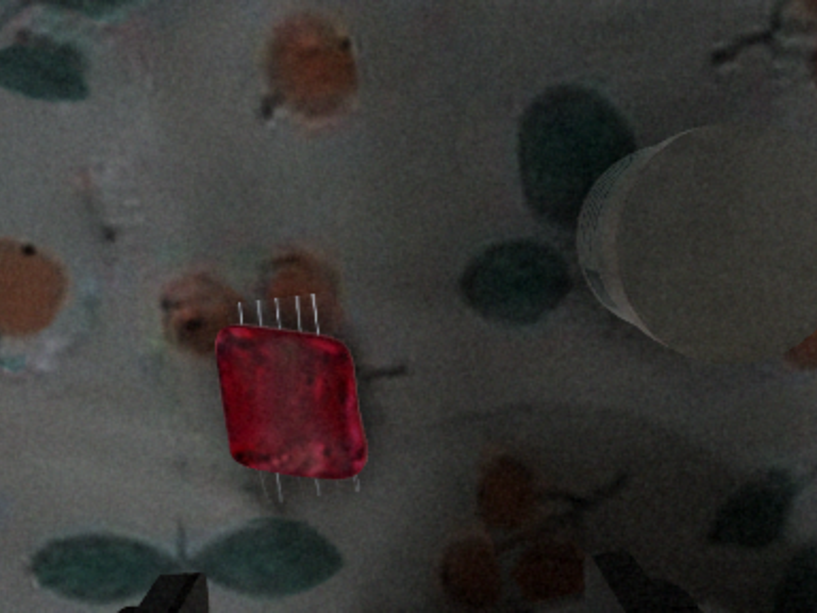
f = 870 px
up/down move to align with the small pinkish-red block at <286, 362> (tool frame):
Up by 3.1 cm
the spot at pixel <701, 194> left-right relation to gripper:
Right
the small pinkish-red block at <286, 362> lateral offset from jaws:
Left by 2.8 cm
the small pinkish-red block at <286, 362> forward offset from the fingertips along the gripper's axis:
7.9 cm
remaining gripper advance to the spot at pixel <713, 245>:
3.8 cm
